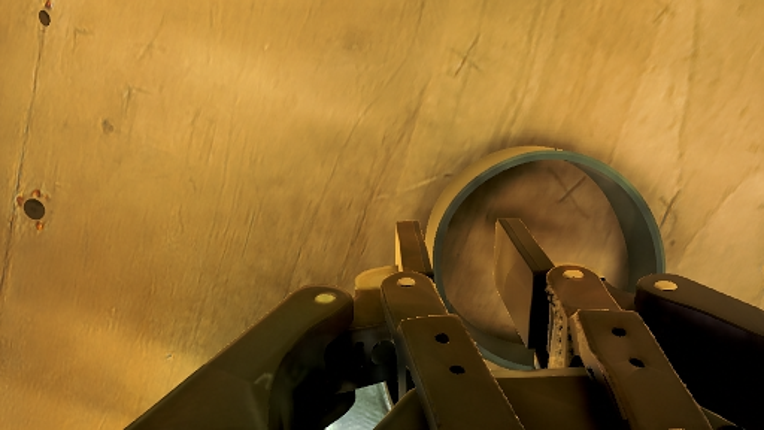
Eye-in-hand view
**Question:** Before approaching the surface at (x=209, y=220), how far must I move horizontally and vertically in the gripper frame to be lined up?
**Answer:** 9.0cm left, 1.4cm down

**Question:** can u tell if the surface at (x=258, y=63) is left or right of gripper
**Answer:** Left

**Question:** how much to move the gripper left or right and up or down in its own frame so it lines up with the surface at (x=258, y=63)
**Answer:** 6.7cm left, 4.8cm up

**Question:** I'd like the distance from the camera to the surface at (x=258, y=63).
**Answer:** 22.5cm

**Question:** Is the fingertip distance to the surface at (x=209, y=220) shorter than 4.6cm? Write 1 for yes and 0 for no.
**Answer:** 0

